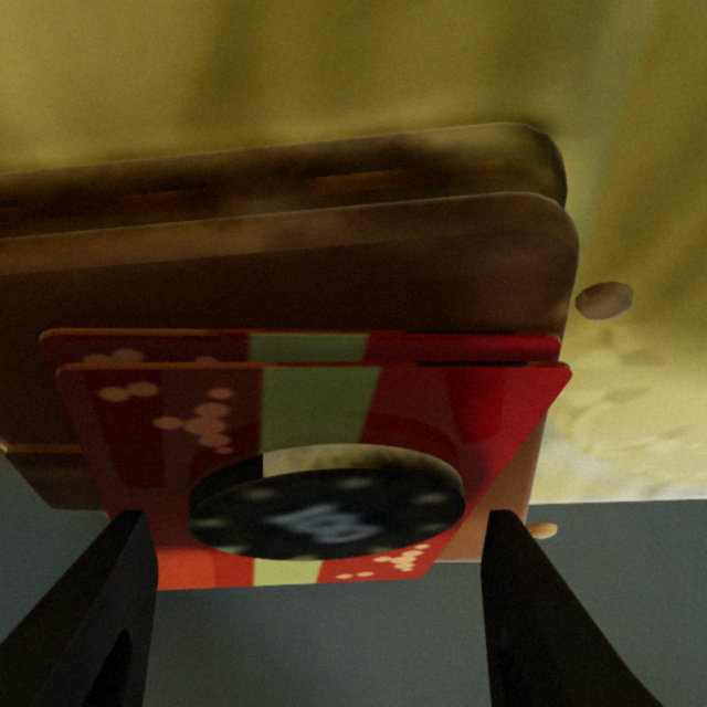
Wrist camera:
Prompt: From this vantage point, how far off is the black poker chip at x=309, y=520, in centimetres? Leave out the unit.
Response: 10.8

Prompt: Depth reading at the surface at x=549, y=373, in centimetres? Leave out the unit.
Response: 8.4

Prompt: Is the separation between the surface at x=264, y=391 and the camera under 3.3 centimeters? Write 1 for yes and 0 for no.
Response: 0

Prompt: What is the depth value of the surface at x=424, y=486, in centimetres? Leave out the unit.
Response: 10.0

Prompt: Figure out whether the surface at x=136, y=540 or the surface at x=307, y=307 is nearer the camera.
Response: surface at x=307, y=307

Prompt: Could you estimate how far the surface at x=114, y=232 is from the camera, in centimetres? Leave out the unit.
Response: 7.6

Prompt: From this vantage point, how far off is the surface at x=477, y=438, in centimetres? Leave out the unit.
Response: 9.7

Prompt: How distant is the surface at x=477, y=438 from the black poker chip at x=309, y=520, in centimetres? Leave out the unit.
Response: 2.8

